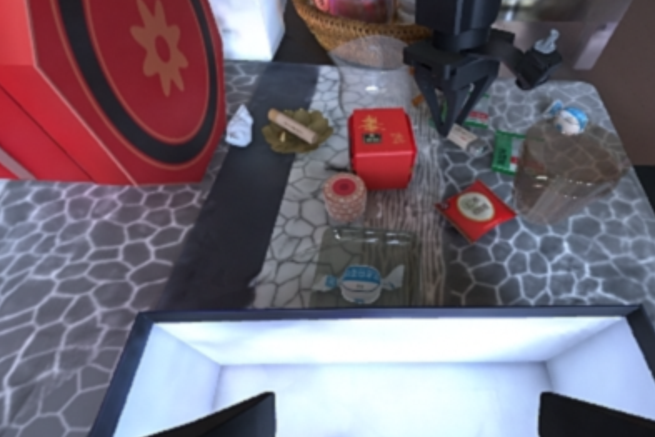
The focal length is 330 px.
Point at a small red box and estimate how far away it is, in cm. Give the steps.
Pixel: (380, 150)
Edges: (380, 108), (383, 190)
Size in pixels = sqrt((383 - 380)^2 + (190 - 108)^2) = 82 px
Actual size ≈ 9.3 cm
Depth = focal length * actual size / size in pixels = 330 * 9.3 / 82 = 37.4 cm
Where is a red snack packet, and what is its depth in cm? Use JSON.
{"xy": [477, 214], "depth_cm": 34.9}
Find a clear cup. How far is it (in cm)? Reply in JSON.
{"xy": [574, 165], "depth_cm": 34.7}
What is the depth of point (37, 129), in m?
0.244
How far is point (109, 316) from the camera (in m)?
0.302
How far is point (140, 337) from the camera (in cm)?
17.8
